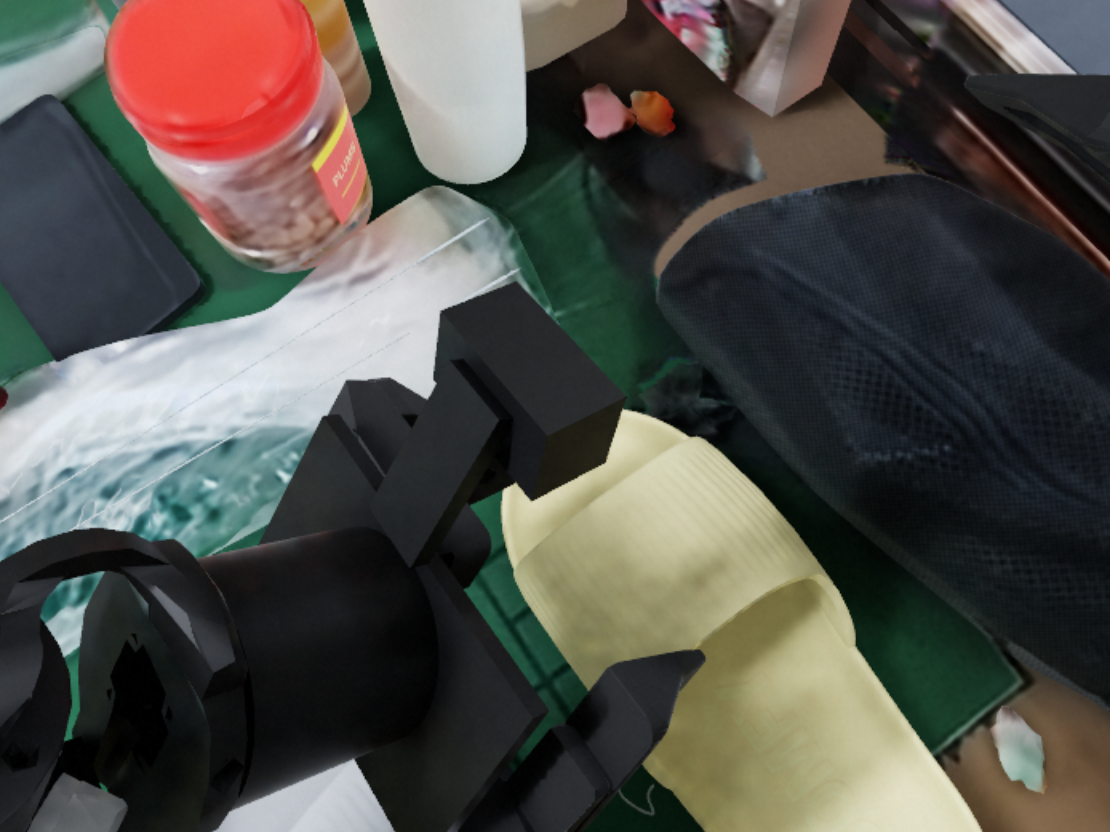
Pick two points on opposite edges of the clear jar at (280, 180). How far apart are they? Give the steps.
Physical span: about 8.3 cm
Opposite edges: (198, 219), (359, 144)
Span in pixels = sqrt((359 - 198)^2 + (219 - 144)^2) = 178 px
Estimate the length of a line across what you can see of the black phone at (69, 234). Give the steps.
Physical span: about 7.9 cm
Opposite edges: (2, 284), (130, 191)
Span in pixels = sqrt((130 - 2)^2 + (284 - 191)^2) = 158 px
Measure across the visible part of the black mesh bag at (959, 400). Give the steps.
Physical span: about 15.1 cm
Opposite edges: (855, 526), (1081, 255)
Span in pixels = sqrt((1081 - 855)^2 + (526 - 255)^2) = 353 px
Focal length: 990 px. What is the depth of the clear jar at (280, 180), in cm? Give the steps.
Depth = focal length * physical span / span in pixels = 990 * 8.3 / 178 = 46.2 cm
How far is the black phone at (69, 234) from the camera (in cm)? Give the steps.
Depth = focal length * physical span / span in pixels = 990 * 7.9 / 158 = 49.5 cm
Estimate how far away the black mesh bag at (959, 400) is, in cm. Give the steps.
Depth = focal length * physical span / span in pixels = 990 * 15.1 / 353 = 42.3 cm
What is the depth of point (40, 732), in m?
0.178
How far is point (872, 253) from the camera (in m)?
0.412
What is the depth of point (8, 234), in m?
0.516
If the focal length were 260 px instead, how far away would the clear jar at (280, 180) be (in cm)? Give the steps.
Depth = focal length * physical span / span in pixels = 260 * 8.3 / 178 = 12.1 cm
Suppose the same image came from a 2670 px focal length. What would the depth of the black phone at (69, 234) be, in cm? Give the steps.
Depth = focal length * physical span / span in pixels = 2670 * 7.9 / 158 = 133.5 cm
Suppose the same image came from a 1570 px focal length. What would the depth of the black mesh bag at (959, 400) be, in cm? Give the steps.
Depth = focal length * physical span / span in pixels = 1570 * 15.1 / 353 = 67.2 cm
